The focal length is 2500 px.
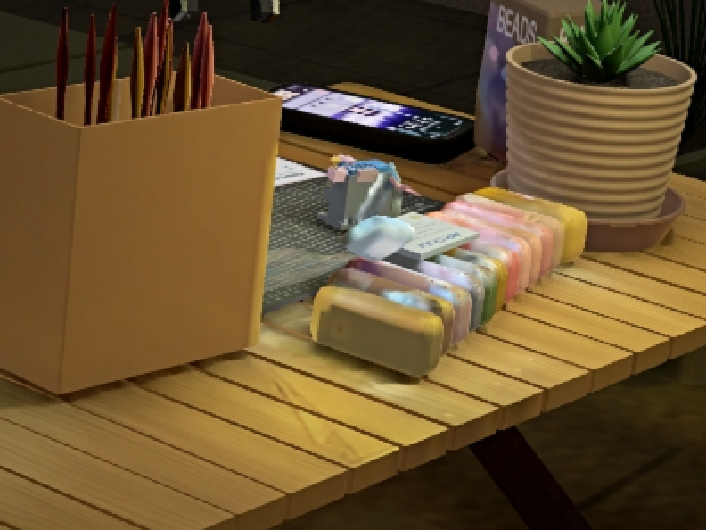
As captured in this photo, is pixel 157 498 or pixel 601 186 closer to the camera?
pixel 157 498

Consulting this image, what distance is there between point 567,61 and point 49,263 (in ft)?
1.642

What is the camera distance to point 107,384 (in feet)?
4.276

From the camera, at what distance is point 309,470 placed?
4.010 feet

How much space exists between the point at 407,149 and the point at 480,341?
37.7 cm

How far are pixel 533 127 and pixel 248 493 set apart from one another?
49.8cm

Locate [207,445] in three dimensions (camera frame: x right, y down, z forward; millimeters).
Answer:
(-72, 89, 1239)

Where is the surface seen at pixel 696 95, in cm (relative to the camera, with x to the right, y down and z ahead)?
(42.2, -20.8, 307.8)

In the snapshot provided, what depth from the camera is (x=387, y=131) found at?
5.884 ft

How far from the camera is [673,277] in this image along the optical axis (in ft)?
5.230

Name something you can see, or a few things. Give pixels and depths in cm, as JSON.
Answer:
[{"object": "black phone", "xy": [430, 136], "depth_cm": 179.1}, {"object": "ribbed pot", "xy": [626, 124], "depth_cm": 159.4}]

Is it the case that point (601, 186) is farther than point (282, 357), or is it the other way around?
point (601, 186)

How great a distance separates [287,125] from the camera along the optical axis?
1.827 metres

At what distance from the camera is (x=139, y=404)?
4.205 feet

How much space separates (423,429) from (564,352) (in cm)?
16.7

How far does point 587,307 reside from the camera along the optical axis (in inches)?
59.67

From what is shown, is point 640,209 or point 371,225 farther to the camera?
point 640,209

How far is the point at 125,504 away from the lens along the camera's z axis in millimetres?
1159
